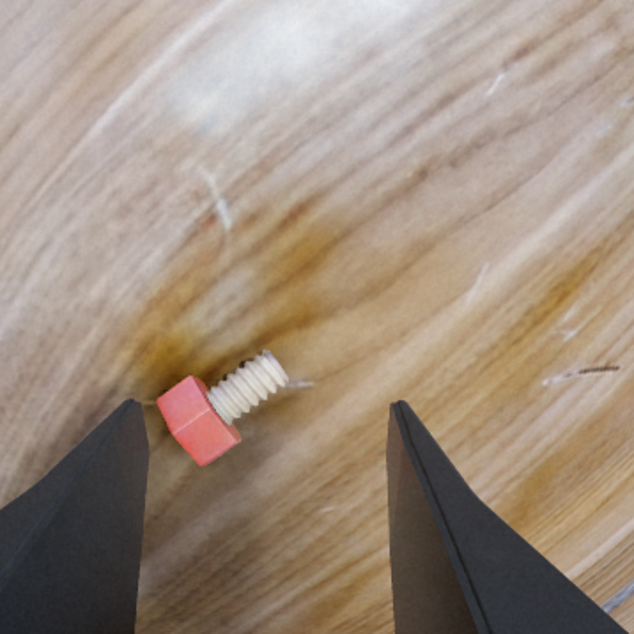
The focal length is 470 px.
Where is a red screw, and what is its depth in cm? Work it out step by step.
Position in the image: (213, 431)
Edges: (174, 437), (278, 363)
Span in the image = √((278 - 174)² + (437 - 363)²) = 128 px
Physical span ≈ 3.3 cm
Depth = focal length × physical span / span in the image = 470 × 3.3 / 128 = 12.1 cm
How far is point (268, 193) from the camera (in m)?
0.117
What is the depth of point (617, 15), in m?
0.100
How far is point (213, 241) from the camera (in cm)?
12.0
